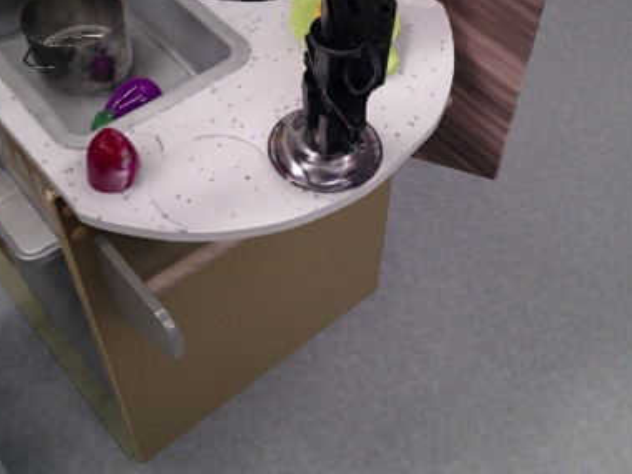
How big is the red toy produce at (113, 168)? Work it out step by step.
True size ≈ 5.0 cm
Edge pixels: (113, 128), (113, 192)
Size in the image = 192 − 128 = 64 px
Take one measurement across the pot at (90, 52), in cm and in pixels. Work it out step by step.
True size ≈ 8.8 cm
Edge pixels: (26, 44), (127, 30)
Size in the image = √((127 − 26)² + (44 − 30)²) = 102 px
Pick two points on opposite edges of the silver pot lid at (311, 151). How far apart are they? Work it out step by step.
True size ≈ 9.0 cm
Edge pixels: (267, 142), (380, 165)
Size in the image = √((380 − 267)² + (165 − 142)²) = 115 px
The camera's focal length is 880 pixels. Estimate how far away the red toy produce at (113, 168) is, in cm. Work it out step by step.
Depth = focal length × true size ÷ size in the image = 880 × 5.0 ÷ 64 = 68.8 cm
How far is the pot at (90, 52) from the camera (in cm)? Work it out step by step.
Depth = focal length × true size ÷ size in the image = 880 × 8.8 ÷ 102 = 75.9 cm
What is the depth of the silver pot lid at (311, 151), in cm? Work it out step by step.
Depth = focal length × true size ÷ size in the image = 880 × 9.0 ÷ 115 = 68.9 cm
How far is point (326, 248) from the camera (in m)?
1.055
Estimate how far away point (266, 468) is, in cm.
107.7
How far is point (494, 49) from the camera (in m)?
0.797
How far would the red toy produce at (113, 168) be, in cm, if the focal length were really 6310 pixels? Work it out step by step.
Depth = focal length × true size ÷ size in the image = 6310 × 5.0 ÷ 64 = 493.0 cm
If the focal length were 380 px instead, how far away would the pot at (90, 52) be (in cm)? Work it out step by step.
Depth = focal length × true size ÷ size in the image = 380 × 8.8 ÷ 102 = 32.8 cm
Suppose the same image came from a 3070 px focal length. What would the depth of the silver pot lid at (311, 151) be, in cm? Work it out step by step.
Depth = focal length × true size ÷ size in the image = 3070 × 9.0 ÷ 115 = 240.3 cm
